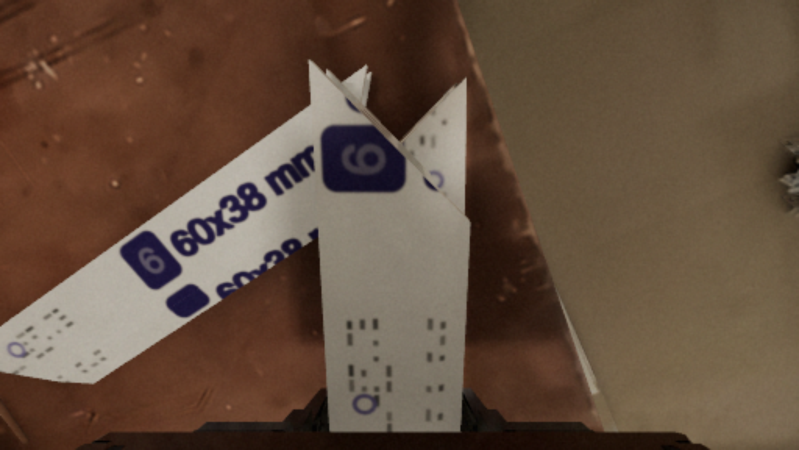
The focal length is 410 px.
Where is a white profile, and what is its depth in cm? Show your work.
Pixel: (412, 344)
Opposite edges: (319, 248), (469, 240)
Apparent size = sqrt((469 - 319)**2 + (248 - 240)**2) = 150 px
Physical size ~ 5.5 cm
Distance from the camera = focal length * physical size / apparent size = 410 * 5.5 / 150 = 15.0 cm
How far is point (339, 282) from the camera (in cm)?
15.2
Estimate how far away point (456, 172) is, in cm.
20.2
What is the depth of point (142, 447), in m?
0.100
